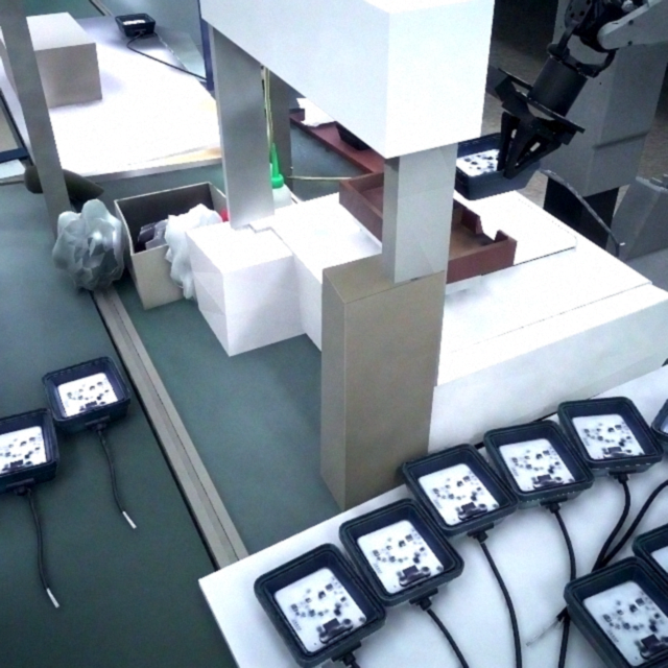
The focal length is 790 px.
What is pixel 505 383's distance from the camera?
1018 millimetres

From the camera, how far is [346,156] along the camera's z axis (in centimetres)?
180.3

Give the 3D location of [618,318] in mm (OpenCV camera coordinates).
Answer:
(378, -20, 1051)

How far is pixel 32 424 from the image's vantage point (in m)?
1.09

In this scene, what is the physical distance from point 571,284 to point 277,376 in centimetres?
45.3

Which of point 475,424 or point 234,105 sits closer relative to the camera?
point 475,424

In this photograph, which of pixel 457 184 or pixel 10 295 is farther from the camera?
pixel 10 295

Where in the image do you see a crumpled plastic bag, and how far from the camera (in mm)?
[74, 248], 1306 mm

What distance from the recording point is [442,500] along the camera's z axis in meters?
0.96

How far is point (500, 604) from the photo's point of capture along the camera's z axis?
2.872 feet

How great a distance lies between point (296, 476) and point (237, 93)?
550 millimetres

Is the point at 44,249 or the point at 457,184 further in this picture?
the point at 44,249

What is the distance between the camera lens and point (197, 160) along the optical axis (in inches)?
70.65

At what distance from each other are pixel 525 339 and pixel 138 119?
1.33 meters

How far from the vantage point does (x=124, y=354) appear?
1.24m

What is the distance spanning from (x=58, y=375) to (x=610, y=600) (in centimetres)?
79.7

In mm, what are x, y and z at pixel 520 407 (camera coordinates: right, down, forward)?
(251, 99, 1068)

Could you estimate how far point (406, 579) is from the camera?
2.840 feet
